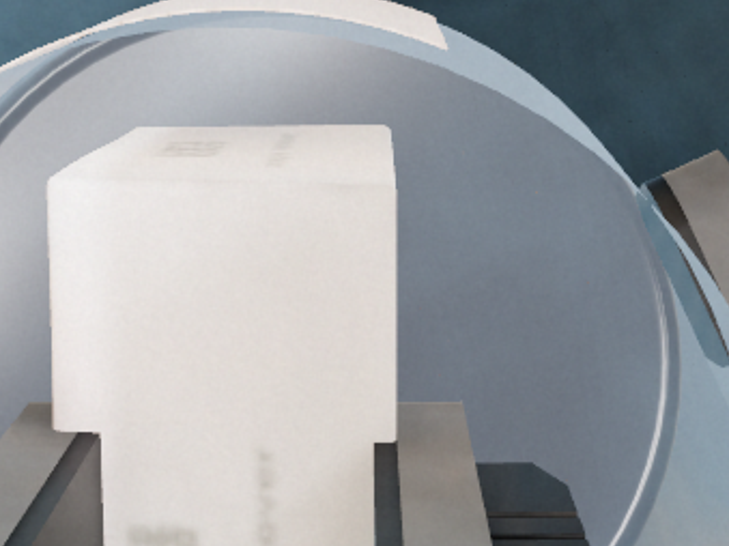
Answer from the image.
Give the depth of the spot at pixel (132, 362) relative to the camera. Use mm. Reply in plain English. The camera sees the spot at pixel (132, 362) at a depth of 112 mm.
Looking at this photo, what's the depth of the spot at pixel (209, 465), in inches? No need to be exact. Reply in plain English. From where the picture was taken, the spot at pixel (209, 465) is about 4 in away.
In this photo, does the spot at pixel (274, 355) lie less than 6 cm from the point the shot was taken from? No.
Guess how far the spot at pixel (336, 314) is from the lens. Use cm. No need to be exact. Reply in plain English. The spot at pixel (336, 314) is at a depth of 11 cm.
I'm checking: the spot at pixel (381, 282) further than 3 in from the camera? Yes.
